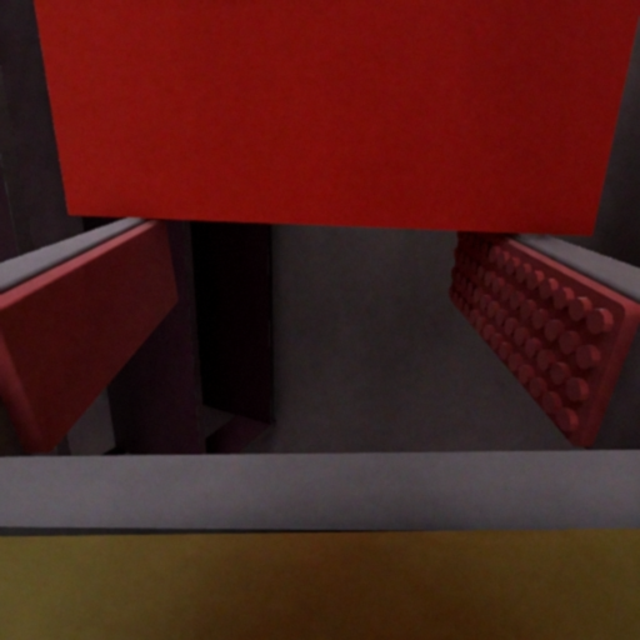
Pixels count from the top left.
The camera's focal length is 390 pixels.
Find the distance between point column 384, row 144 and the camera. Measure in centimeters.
7.3 cm.
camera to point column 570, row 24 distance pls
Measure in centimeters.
6.2 cm.
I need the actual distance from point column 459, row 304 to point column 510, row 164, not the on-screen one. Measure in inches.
1.4 in.
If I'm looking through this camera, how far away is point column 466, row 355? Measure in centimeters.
49.9 cm.
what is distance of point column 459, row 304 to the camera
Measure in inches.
3.7 in.
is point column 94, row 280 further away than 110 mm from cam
No.
